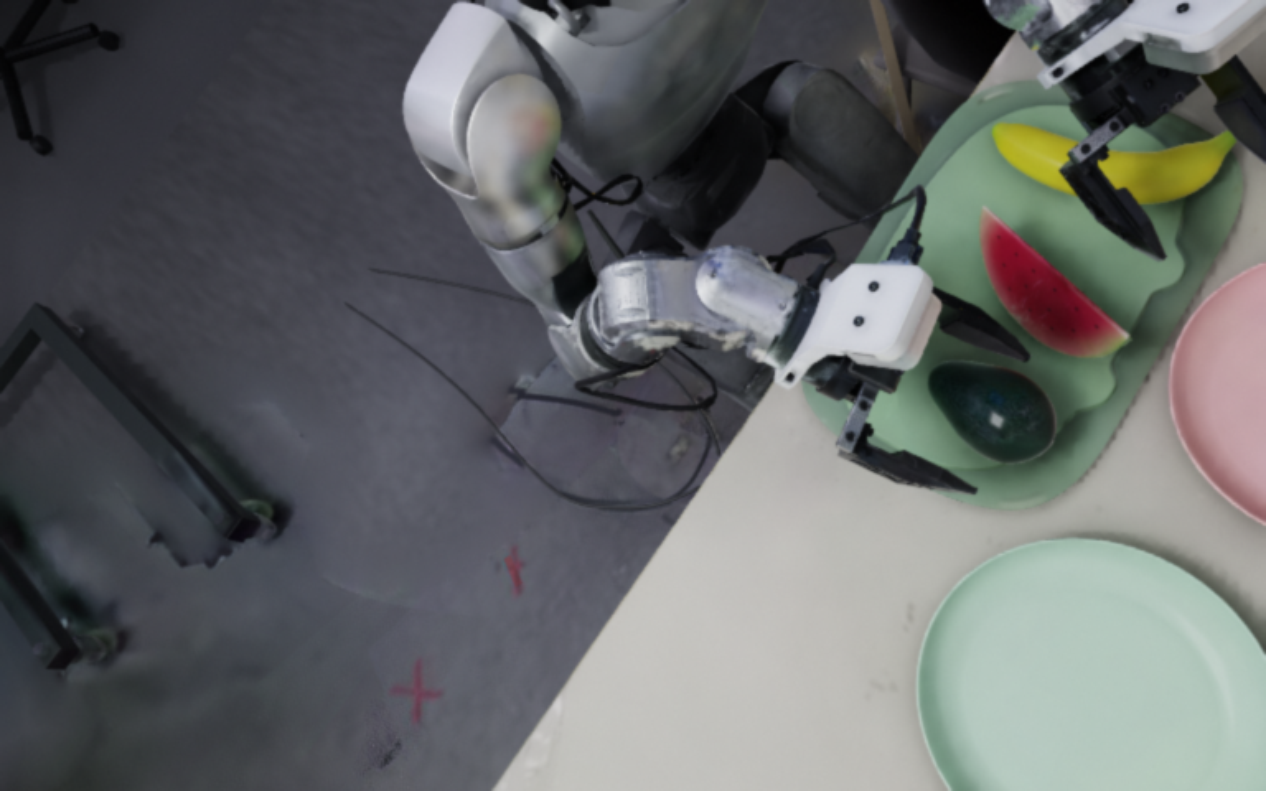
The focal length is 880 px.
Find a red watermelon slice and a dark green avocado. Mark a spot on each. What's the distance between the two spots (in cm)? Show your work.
Red watermelon slice: at (1090, 335), depth ~ 55.7 cm
Dark green avocado: at (983, 419), depth ~ 55.6 cm
Offset across the image ~ 8.6 cm
Depth offset = 55.7 - 55.6 = 0.1 cm
Straight-line distance = sqrt(offset across the image**2 + depth offset**2) = sqrt(8.6**2 + 0.1**2) = 8.6 cm
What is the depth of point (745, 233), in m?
1.623
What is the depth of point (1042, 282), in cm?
57.6
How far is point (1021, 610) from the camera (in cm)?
56.2
